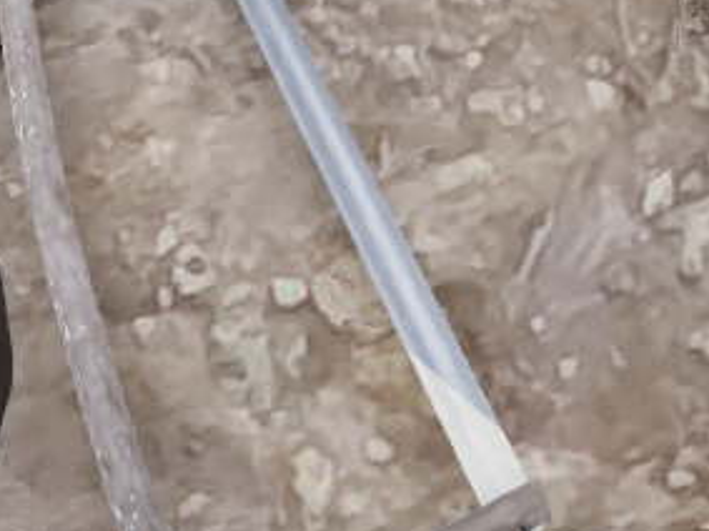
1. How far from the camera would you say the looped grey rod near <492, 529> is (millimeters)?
356
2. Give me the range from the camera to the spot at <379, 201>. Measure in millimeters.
418
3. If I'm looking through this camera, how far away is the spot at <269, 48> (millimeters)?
456
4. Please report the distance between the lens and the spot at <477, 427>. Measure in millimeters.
376
